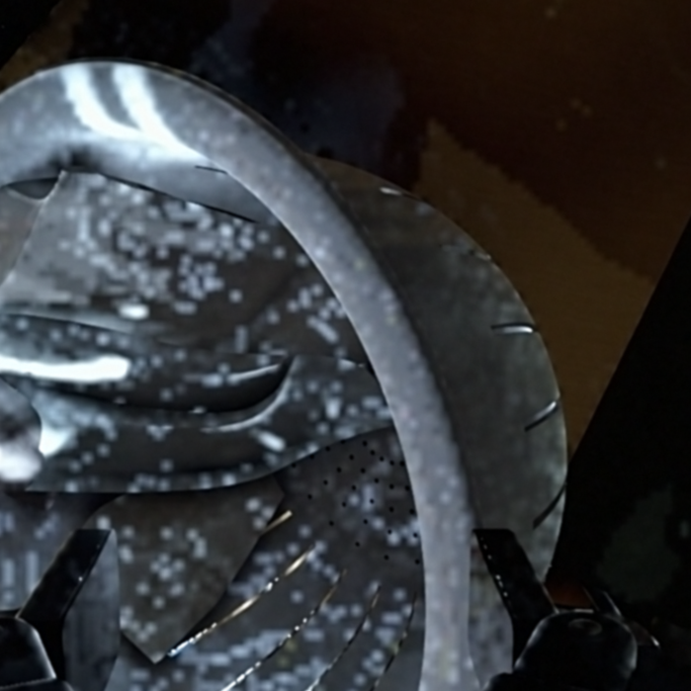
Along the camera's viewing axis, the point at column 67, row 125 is thirty centimetres out.
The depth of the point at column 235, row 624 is forty-three centimetres.
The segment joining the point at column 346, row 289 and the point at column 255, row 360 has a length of nineteen centimetres.
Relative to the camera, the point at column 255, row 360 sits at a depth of forty-three centimetres.
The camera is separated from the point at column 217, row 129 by twenty-six centimetres.
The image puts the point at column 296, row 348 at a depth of forty-four centimetres.
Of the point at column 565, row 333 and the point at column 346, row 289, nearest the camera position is the point at column 346, row 289.
